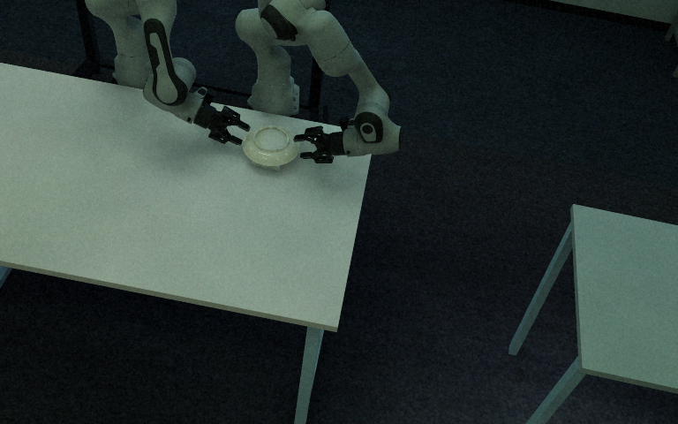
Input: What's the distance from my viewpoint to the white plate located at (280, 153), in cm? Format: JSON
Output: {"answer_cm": 221}
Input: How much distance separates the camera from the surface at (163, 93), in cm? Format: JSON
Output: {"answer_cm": 204}
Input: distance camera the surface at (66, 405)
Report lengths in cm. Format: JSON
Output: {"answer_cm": 245}
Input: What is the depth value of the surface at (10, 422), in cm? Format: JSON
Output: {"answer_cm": 239}
